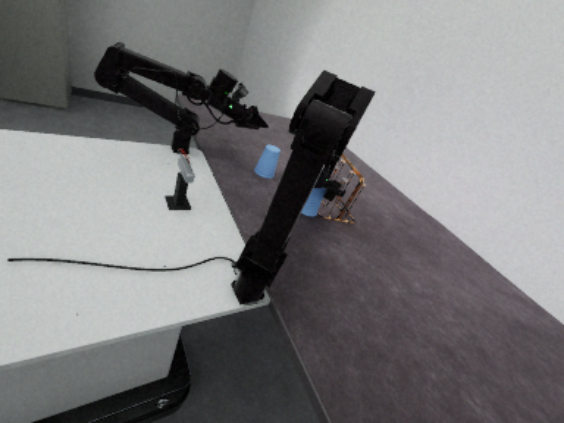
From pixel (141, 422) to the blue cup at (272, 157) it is 0.97 m.
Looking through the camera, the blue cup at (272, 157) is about 0.98 m away.
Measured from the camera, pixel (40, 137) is 0.74 m away.
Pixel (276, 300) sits 0.59 m from the camera.
